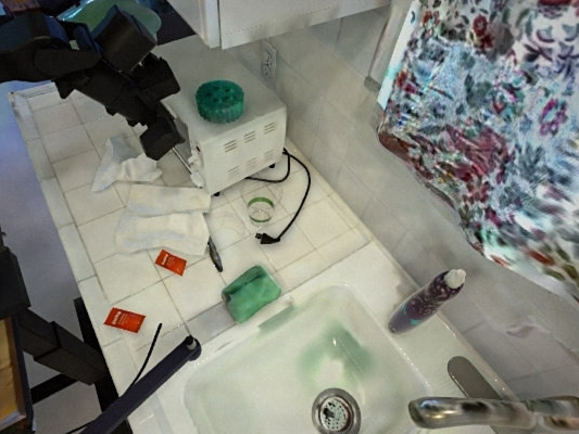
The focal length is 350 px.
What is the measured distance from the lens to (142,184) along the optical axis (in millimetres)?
861

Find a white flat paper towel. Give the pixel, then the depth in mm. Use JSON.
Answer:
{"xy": [188, 232], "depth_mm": 811}

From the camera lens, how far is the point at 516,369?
0.655 meters

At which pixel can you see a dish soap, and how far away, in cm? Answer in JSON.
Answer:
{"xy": [448, 284], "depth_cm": 57.7}

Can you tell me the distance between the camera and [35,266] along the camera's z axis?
1671mm

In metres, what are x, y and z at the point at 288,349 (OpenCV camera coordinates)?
(-0.003, 0.327, 0.859)

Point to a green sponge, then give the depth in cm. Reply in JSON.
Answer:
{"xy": [239, 297], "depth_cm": 73.3}

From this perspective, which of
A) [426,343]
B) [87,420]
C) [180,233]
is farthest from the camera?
[87,420]

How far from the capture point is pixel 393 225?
0.777 meters

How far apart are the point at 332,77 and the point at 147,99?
38.2cm

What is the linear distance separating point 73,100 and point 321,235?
2.742 feet

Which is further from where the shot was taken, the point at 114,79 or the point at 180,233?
the point at 180,233

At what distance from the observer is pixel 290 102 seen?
919mm

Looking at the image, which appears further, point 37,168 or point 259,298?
point 37,168

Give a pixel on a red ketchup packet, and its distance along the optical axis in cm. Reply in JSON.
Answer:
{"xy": [174, 264], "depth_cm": 76.9}

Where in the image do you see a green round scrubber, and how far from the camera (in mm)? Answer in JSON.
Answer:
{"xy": [213, 93], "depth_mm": 742}

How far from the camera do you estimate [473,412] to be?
1.579 feet

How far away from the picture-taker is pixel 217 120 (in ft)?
2.424

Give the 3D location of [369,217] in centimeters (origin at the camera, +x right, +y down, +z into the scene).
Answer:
(19.3, 0.1, 84.1)

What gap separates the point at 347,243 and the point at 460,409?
43.1cm

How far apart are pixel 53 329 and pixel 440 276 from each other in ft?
3.565

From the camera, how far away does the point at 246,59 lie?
1.022m

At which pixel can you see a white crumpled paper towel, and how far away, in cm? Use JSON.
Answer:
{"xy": [118, 160], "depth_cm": 89.6}
